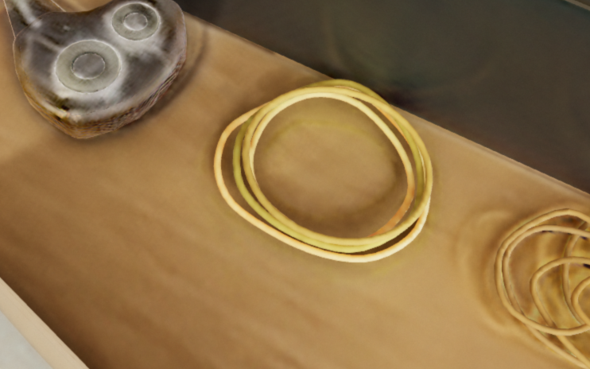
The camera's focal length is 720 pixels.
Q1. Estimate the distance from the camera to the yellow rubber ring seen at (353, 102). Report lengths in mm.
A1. 222 mm

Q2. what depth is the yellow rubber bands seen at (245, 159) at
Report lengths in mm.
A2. 206 mm

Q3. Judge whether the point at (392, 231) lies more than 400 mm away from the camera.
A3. No

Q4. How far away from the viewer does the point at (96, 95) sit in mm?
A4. 210 mm

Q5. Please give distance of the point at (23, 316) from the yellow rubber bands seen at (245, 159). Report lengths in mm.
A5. 79 mm

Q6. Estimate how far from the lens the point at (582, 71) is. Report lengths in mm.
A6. 179 mm

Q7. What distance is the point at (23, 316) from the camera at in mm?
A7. 148 mm

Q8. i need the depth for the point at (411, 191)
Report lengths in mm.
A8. 209 mm

